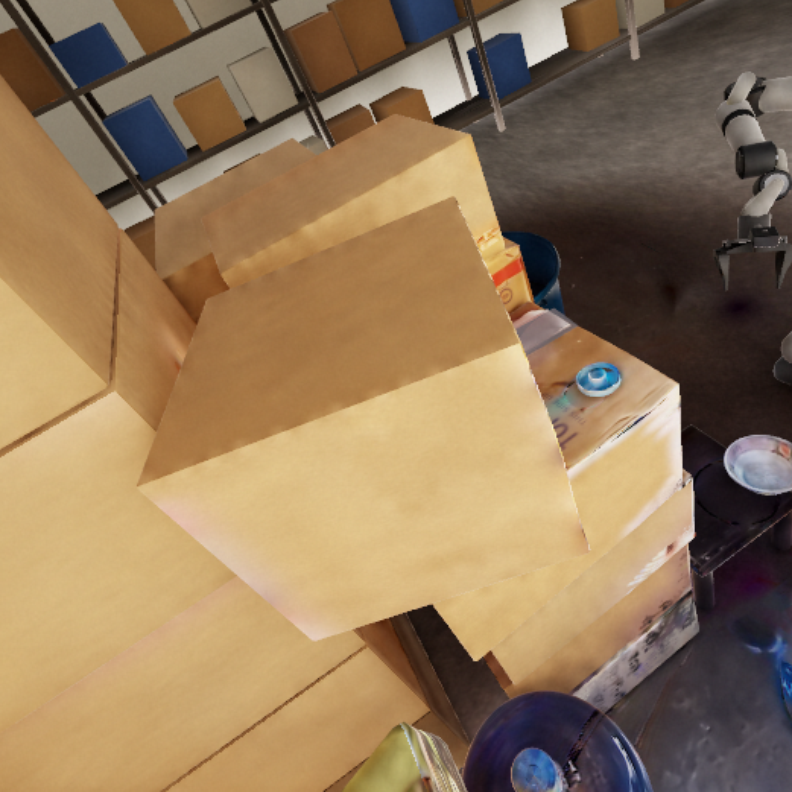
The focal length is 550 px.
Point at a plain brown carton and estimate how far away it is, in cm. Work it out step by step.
Location: (394, 350)
Endpoints: (172, 519), (530, 370)
Size in the image = √((530 − 172)² + (519 − 370)²) = 388 px
Real size ≈ 32.7 cm
Depth = focal length × real size ÷ size in the image = 550 × 32.7 ÷ 388 = 46.4 cm
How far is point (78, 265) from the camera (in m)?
0.60
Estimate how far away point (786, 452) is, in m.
1.17
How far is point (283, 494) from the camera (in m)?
0.47
